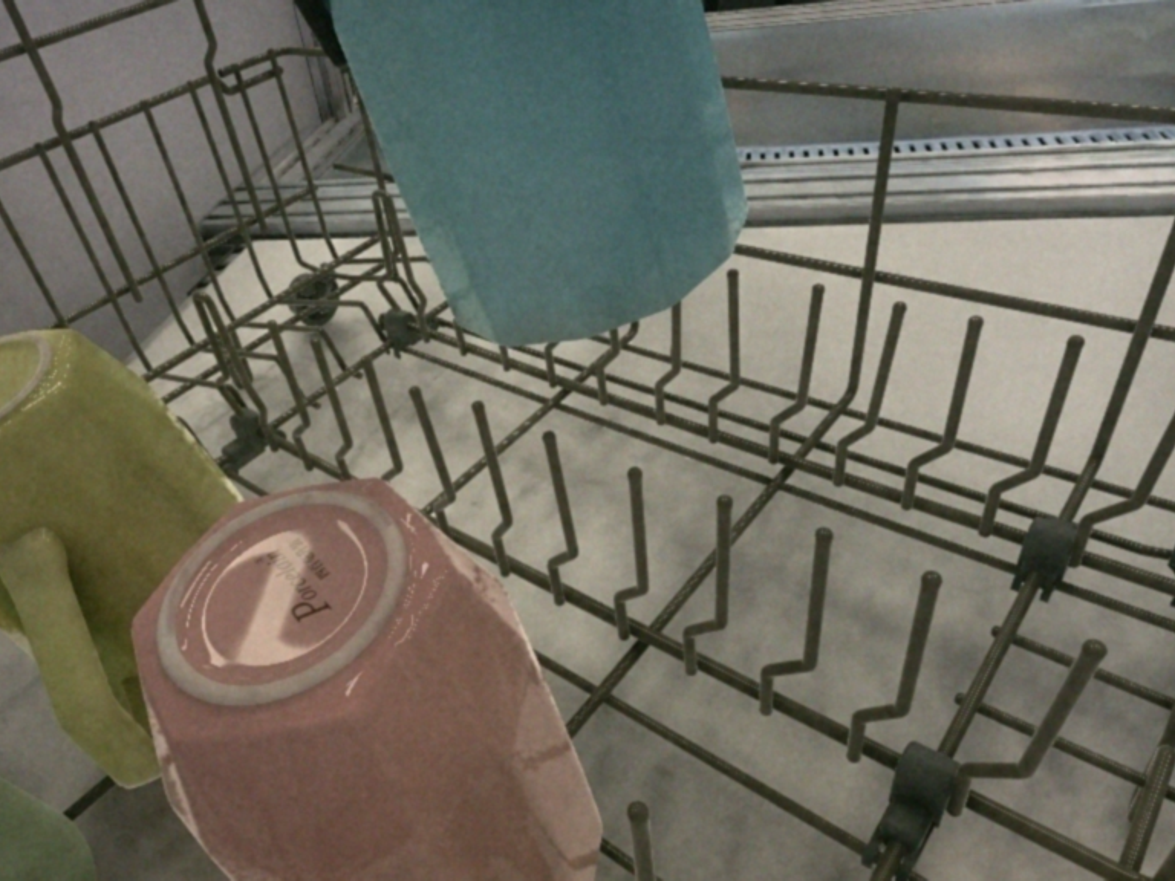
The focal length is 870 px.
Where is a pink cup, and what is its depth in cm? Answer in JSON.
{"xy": [280, 696], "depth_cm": 13.9}
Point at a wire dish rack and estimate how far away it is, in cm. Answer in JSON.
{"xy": [1047, 545], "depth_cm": 27.3}
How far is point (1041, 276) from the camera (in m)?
0.49
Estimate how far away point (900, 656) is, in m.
0.31
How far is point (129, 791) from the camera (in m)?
0.31
